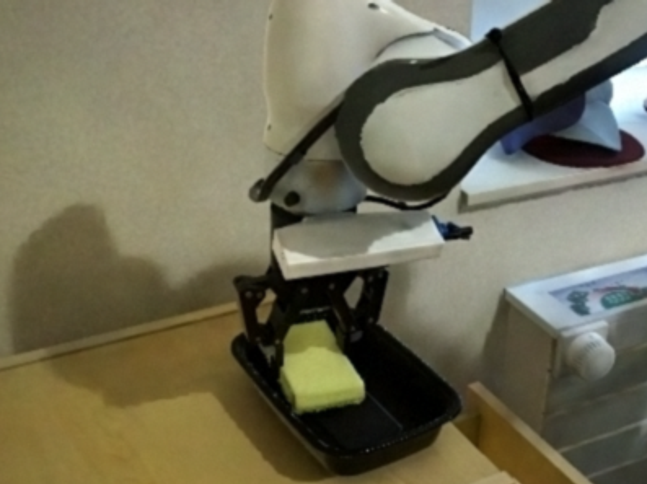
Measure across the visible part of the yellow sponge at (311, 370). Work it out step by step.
True size: about 6.7 cm
Edge pixels: (281, 386), (342, 355)
Size in the image = sqrt((342 - 281)^2 + (386 - 355)^2) = 68 px
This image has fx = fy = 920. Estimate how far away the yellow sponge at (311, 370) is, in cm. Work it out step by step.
Depth = focal length * true size / size in the image = 920 * 6.7 / 68 = 90.6 cm
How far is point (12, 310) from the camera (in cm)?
102.0
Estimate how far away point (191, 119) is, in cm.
101.3
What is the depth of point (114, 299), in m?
1.070
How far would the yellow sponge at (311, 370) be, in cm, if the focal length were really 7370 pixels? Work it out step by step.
Depth = focal length * true size / size in the image = 7370 * 6.7 / 68 = 726.2 cm
